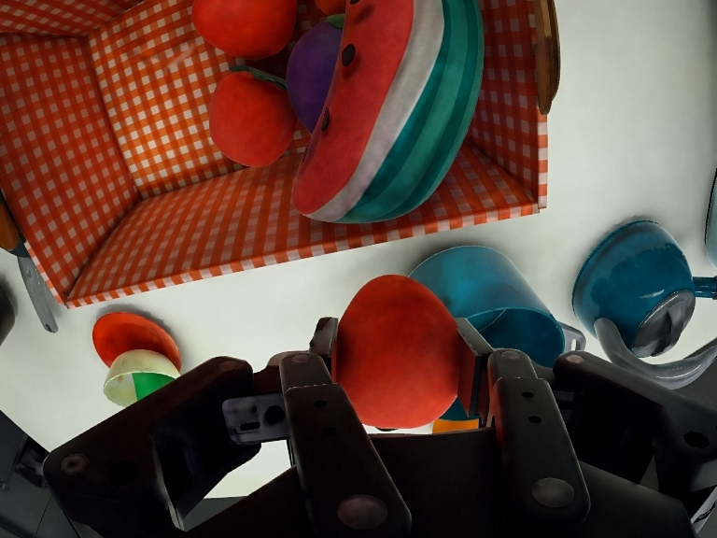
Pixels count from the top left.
The vector from the toy watermelon slice located at (372,111) to the kettle lid located at (675,315) has a length of 280 mm.
The vector from the teal kettle located at (599,289) to the red toy fruit located at (241,127) has a length of 286 mm.
The vector from pixel (615,16) to the cream bowl located at (145,362) has a length of 458 mm.
The vector from pixel (225,279) to pixel (480,421) has a length of 232 mm.
